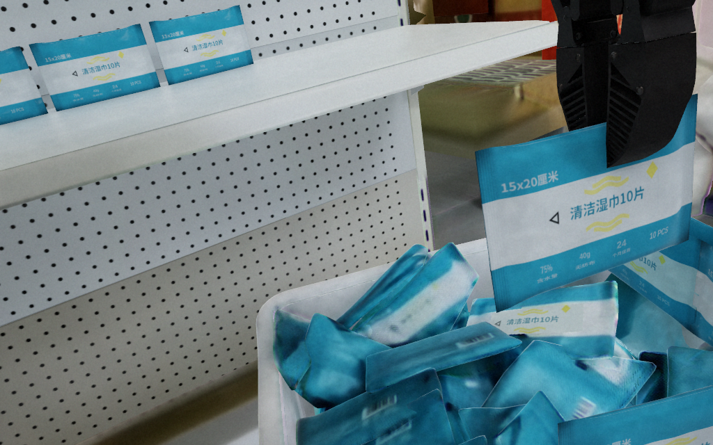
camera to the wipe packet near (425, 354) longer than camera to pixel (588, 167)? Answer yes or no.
yes
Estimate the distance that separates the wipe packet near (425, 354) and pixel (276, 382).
4.7 in
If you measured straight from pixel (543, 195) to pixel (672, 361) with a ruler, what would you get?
9.4 in
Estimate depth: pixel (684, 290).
16.7 in
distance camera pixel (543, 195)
10.1 in
